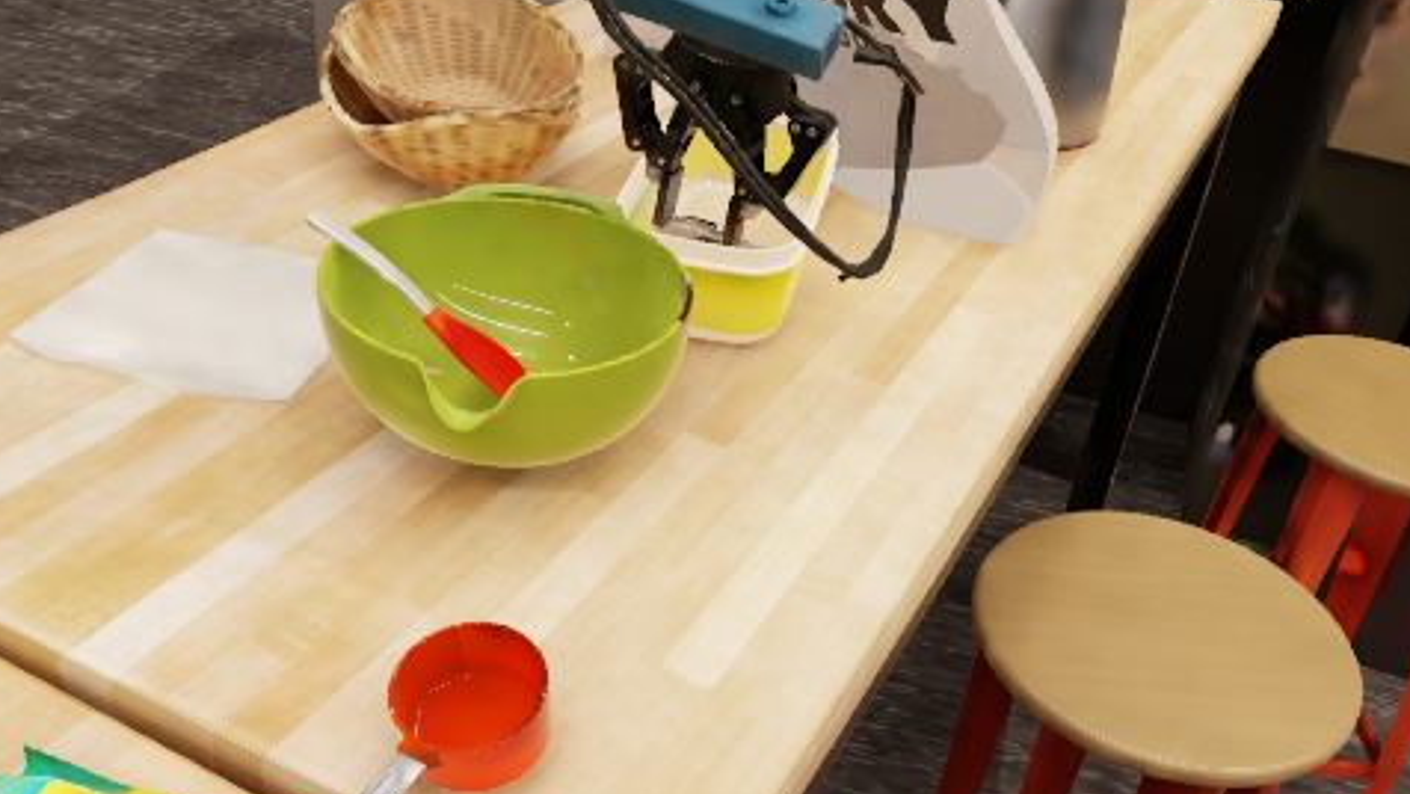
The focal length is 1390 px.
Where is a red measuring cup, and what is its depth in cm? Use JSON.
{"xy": [475, 715], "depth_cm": 56.4}
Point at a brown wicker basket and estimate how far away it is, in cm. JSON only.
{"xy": [525, 63], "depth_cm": 104.4}
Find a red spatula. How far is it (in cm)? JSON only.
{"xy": [481, 359], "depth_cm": 73.4}
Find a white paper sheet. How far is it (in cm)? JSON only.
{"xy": [143, 327], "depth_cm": 77.3}
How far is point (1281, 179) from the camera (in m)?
2.401
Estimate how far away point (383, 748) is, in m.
0.556
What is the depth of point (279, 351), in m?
0.773
